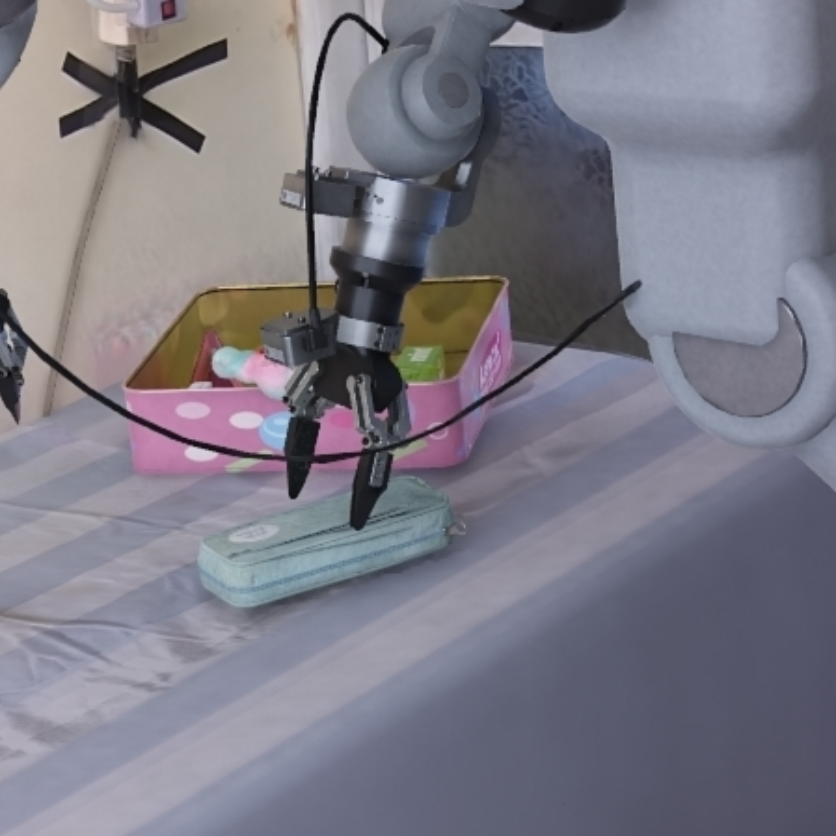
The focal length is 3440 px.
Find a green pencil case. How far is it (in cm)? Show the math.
Pixel: (310, 550)
Edge pixels: (201, 580), (450, 504)
Size in pixels = √((450 − 201)² + (580 − 504)²) = 260 px
True size ≈ 19.4 cm
Distance = focal length × true size / size in pixels = 3440 × 19.4 / 260 = 256.7 cm
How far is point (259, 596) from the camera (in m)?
2.469
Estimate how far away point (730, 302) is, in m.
2.231
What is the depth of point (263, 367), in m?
2.695
